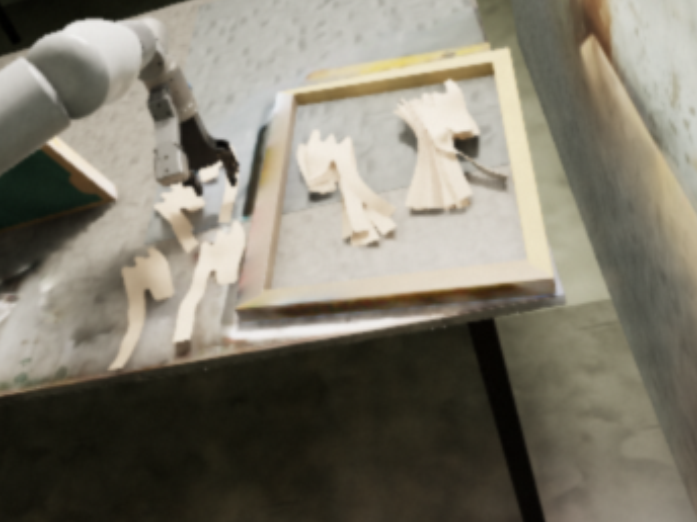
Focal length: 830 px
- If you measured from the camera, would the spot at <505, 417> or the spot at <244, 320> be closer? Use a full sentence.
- From the camera's viewpoint, the closer of the spot at <505, 417> and the spot at <244, 320> is the spot at <244, 320>.
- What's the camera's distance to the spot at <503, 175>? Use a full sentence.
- The z-distance from the camera to the spot at <503, 175> is 1160 millimetres.
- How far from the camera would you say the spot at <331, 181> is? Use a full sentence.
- Seen from the camera, the spot at <331, 181> lies at a depth of 1269 millimetres.
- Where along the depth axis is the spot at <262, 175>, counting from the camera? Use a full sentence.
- In camera coordinates, the spot at <262, 175> has a depth of 1297 millimetres.
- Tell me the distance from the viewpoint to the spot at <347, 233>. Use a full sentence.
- The spot at <347, 233> is at a depth of 1181 millimetres.
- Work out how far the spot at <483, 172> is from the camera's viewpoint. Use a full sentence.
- The camera depth at the spot at <483, 172> is 1192 millimetres.
